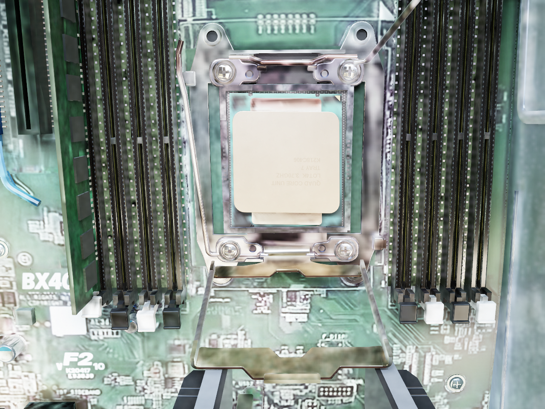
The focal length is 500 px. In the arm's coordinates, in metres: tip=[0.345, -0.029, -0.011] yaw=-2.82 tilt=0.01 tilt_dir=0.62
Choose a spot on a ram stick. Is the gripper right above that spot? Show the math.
Ram stick: at (66, 102)
Where the gripper would land: (293, 316)
Error right in the image ≈ -0.082 m
Error up in the image ≈ 0.090 m
Image right, in the arm's axes = (cos(yaw), sin(yaw)) = (cos(-2.82), sin(-2.82)) = (-0.949, -0.316)
Image up, in the arm's axes = (-sin(yaw), cos(yaw)) = (0.316, -0.949)
Move = error right × image right + error up × image up = -0.082 × (-0.949, -0.316) + 0.090 × (0.316, -0.949) = (0.106, -0.059) m
Goal = tip + move = (0.345, -0.029) + (0.106, -0.059) = (0.451, -0.088) m
Length of the move = √(0.106² + (-0.059)²) = 0.121 m
Lined up (within 0.02 m)? 0.121 ≥ 0.02, so no
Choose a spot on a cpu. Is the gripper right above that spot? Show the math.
Cpu: at (271, 156)
Where the gripper would land: (293, 316)
Error right in the image ≈ -0.009 m
Error up in the image ≈ 0.070 m
Image right, in the arm's axes = (cos(yaw), sin(yaw)) = (cos(-2.82), sin(-2.82)) = (-0.949, -0.316)
Image up, in the arm's axes = (-sin(yaw), cos(yaw)) = (0.316, -0.949)
Move = error right × image right + error up × image up = -0.009 × (-0.949, -0.316) + 0.070 × (0.316, -0.949) = (0.031, -0.064) m
Goal = tip + move = (0.345, -0.029) + (0.031, -0.064) = (0.376, -0.093) m
Length of the move = √(0.031² + (-0.064)²) = 0.071 m
Lined up (within 0.02 m)? 0.071 ≥ 0.02, so no
